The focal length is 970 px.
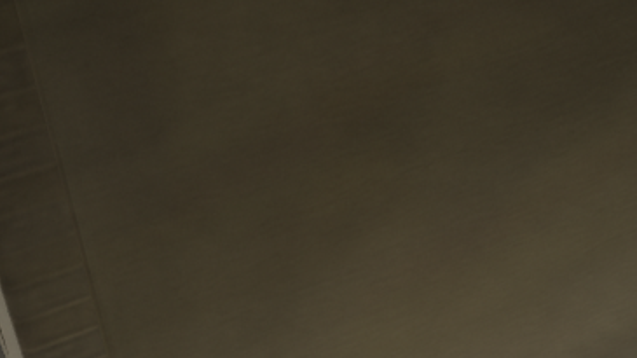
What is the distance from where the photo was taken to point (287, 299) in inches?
5.21

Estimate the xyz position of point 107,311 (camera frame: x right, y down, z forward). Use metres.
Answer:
(-0.026, 0.016, 0.119)

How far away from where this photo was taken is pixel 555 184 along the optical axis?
0.486ft

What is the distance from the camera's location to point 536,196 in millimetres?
147

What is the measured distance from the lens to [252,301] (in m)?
0.129

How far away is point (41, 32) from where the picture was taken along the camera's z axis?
0.330 feet

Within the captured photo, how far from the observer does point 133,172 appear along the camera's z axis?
0.113m

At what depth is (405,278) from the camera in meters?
0.141

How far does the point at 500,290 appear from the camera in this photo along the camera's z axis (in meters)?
0.152

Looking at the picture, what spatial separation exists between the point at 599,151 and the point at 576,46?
0.019 meters

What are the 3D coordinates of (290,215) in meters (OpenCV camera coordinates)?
(-0.004, 0.005, 0.127)

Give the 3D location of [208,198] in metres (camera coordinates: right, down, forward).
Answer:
(-0.014, 0.002, 0.119)

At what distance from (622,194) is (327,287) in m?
0.053

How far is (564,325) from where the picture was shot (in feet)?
0.537
